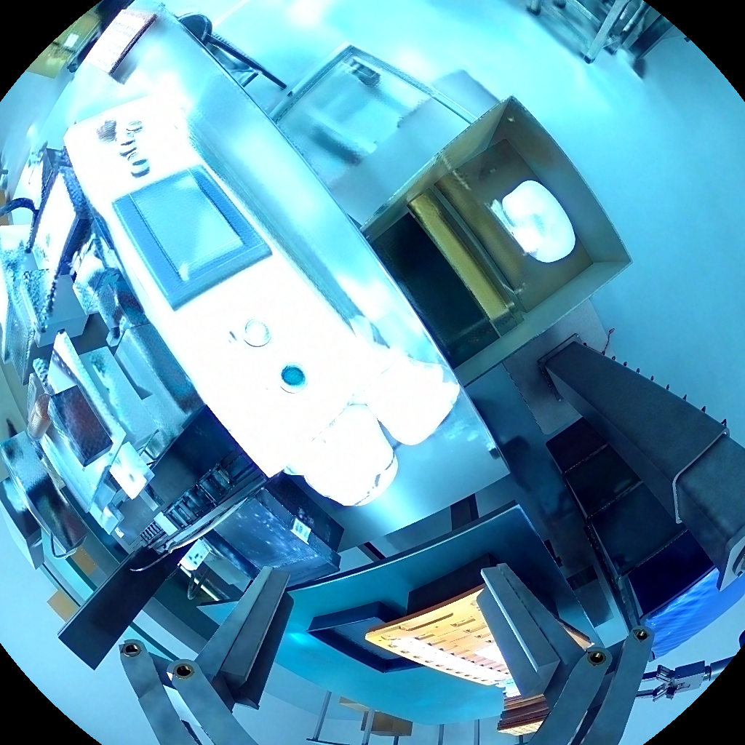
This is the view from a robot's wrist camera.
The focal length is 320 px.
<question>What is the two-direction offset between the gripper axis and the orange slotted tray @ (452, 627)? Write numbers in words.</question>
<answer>Nine centimetres to the right; twenty-two centimetres down</answer>
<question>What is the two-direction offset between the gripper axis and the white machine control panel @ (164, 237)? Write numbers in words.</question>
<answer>Twenty-seven centimetres to the left; twenty-seven centimetres up</answer>
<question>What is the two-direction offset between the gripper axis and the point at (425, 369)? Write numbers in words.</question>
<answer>Seven centimetres to the right; eleven centimetres up</answer>
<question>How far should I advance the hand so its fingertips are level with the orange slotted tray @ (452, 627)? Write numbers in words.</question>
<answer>Seventeen centimetres</answer>
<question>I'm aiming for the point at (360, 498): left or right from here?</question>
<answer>Left</answer>
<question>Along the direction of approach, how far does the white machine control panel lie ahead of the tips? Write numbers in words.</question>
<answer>Nineteen centimetres</answer>
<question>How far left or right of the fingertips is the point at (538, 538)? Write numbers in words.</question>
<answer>Twenty-three centimetres to the right</answer>
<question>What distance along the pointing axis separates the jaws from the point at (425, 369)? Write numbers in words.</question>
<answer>Thirty-three centimetres</answer>
